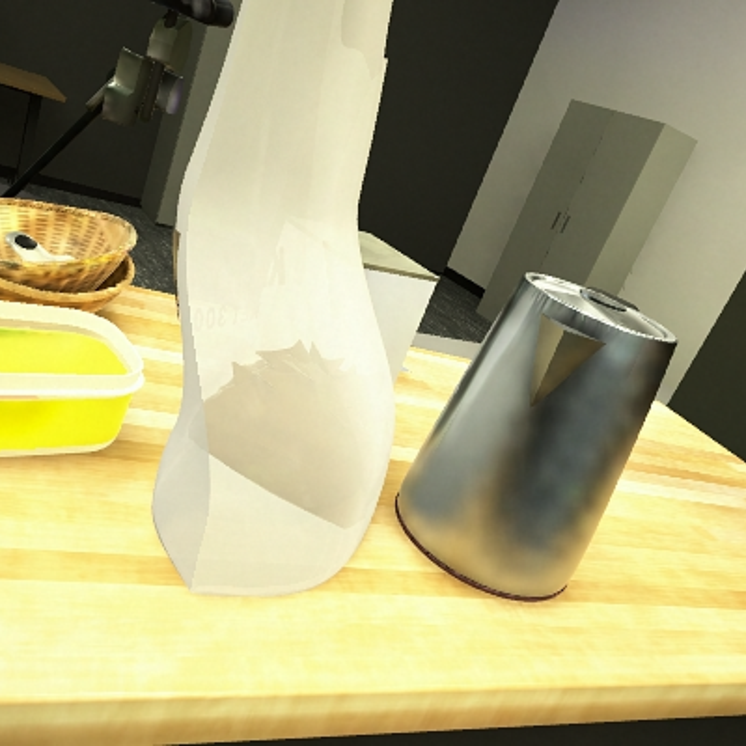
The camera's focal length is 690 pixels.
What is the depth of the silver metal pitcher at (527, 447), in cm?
50.0
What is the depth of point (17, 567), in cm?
38.6
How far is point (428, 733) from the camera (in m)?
0.451
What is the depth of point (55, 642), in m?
0.350
